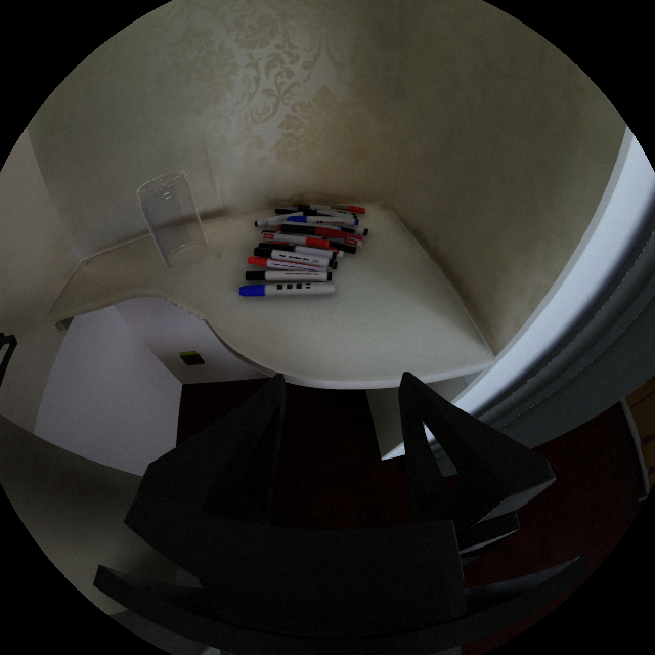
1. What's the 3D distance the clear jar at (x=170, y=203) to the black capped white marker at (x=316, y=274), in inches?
Roughly 10.8 inches in a straight line.
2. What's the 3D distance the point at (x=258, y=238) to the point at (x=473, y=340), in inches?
Roughly 17.0 inches in a straight line.
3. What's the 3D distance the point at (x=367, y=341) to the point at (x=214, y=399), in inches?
Roughly 43.4 inches in a straight line.
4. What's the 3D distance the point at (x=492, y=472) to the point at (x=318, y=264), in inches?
Roughly 14.7 inches in a straight line.
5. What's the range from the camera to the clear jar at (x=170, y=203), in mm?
314 millimetres or so.
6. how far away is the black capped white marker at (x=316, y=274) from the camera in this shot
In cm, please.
About 37.6 centimetres from the camera.
